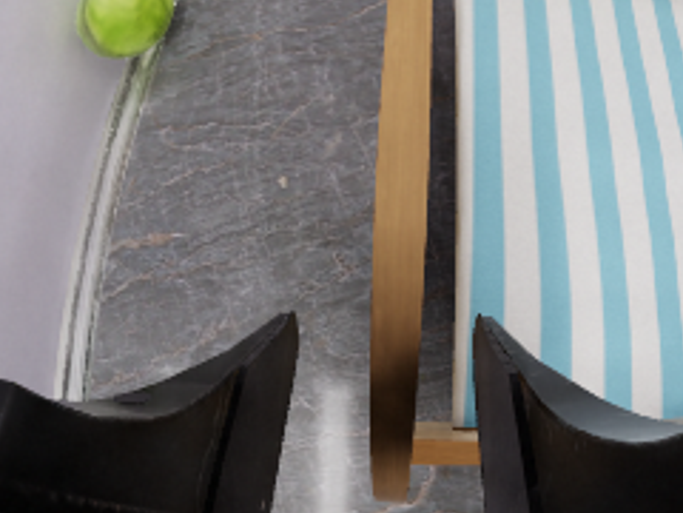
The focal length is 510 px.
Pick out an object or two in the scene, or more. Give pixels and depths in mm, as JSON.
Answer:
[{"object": "wooden pet bed", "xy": [633, 135], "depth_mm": 290}]

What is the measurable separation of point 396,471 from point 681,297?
0.226 meters

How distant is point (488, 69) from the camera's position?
0.978 feet

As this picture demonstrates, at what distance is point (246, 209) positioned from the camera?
1.322ft

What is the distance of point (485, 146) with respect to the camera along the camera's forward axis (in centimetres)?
28.4

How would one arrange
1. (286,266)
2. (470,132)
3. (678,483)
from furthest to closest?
(286,266), (470,132), (678,483)

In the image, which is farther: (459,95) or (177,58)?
(177,58)

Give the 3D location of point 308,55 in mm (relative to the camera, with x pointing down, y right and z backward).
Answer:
(-181, -32, -438)

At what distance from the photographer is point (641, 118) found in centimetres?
29.4

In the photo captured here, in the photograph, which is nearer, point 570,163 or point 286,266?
point 570,163

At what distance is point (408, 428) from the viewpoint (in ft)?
0.445

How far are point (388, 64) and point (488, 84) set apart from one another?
0.648ft

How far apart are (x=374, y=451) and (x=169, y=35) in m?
0.465

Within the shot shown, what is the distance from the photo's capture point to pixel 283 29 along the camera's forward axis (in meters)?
0.450

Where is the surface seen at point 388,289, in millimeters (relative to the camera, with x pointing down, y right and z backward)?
(8, 11, -122)

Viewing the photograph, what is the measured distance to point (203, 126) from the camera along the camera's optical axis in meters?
0.429

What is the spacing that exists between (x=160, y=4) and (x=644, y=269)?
0.460 m

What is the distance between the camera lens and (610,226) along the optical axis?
0.277m
